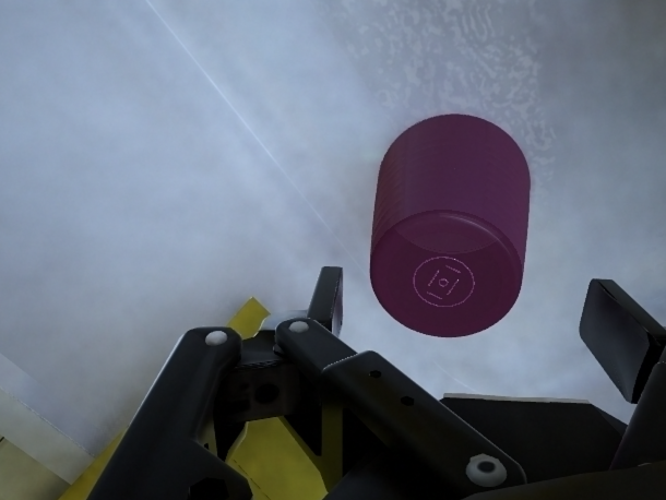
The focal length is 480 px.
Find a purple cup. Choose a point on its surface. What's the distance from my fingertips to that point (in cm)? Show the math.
Where the fingertips would meet: pixel (457, 284), depth ≈ 17.2 cm
Purple cup: pixel (452, 224), depth ≈ 16.5 cm
Ahead = object depth - fingertip depth = 16.5 - 17.2 = -0.7 cm
Right of the fingertips ≈ -0.3 cm
Down from the fingertips ≈ -2.1 cm
Total distance = √(ahead² + right² + down²) = √((-0.7)² + (-0.3)² + (-2.1)²) = 2.2 cm
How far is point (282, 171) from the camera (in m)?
0.250
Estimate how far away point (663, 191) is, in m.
0.229
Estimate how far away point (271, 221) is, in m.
0.245
